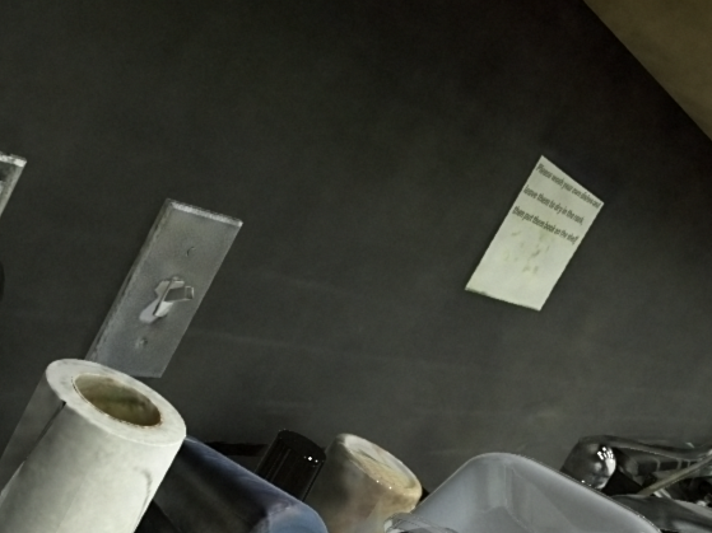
The paper towel roll seen at x=38, y=520 sits 0.385 m from the camera.
The straight-line distance between the point at x=97, y=498 and the paper towel roll seen at x=38, y=520 is 0.026 m.
The scene depth at the point at x=640, y=359 is 1.351 m.
